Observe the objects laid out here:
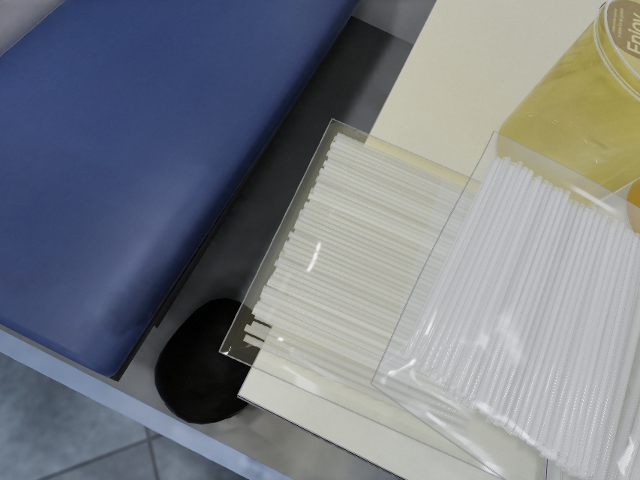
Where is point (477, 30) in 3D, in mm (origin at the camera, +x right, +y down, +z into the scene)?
(208, -277, 572)

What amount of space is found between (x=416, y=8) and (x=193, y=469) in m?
1.619

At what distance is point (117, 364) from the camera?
655 millimetres

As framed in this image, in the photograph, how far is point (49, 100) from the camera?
0.760 metres

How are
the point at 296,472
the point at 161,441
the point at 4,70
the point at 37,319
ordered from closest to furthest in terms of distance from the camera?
the point at 37,319 → the point at 4,70 → the point at 296,472 → the point at 161,441

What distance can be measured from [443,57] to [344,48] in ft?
3.774

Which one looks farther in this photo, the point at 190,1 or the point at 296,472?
the point at 296,472

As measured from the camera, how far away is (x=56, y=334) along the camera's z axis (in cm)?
61.4

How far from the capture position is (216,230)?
3.891ft

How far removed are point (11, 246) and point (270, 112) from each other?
508mm

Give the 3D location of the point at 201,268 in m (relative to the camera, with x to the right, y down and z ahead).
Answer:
(-0.324, 0.079, 1.158)

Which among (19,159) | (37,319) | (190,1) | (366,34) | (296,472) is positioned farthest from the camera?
(366,34)

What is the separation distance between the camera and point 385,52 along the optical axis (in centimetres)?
161.2

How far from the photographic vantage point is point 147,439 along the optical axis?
1.081 m

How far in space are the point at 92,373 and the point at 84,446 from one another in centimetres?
20.2

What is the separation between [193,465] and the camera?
1077mm

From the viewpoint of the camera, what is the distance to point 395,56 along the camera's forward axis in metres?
1.614

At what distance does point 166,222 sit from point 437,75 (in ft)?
1.565

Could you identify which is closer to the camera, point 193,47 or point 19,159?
point 19,159

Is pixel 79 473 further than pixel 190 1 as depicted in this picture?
Yes

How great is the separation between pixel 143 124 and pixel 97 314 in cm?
35.1

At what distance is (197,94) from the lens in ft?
2.703

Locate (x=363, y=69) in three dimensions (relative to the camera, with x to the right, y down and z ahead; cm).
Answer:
(15.6, -61.9, 155.9)
